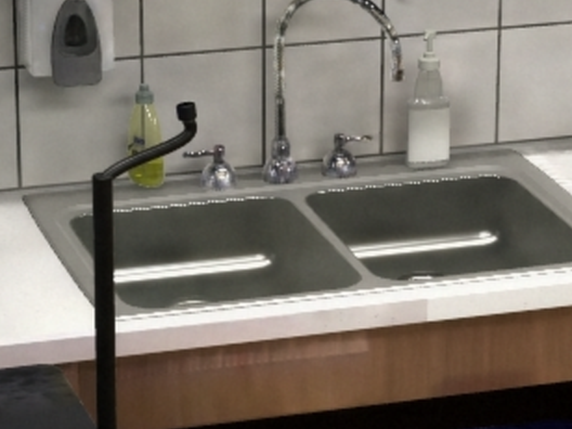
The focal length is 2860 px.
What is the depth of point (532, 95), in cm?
476.3
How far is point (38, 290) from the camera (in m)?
4.118
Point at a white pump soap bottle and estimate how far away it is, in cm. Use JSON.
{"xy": [433, 119], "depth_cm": 461.3}
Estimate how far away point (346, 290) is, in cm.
412.0
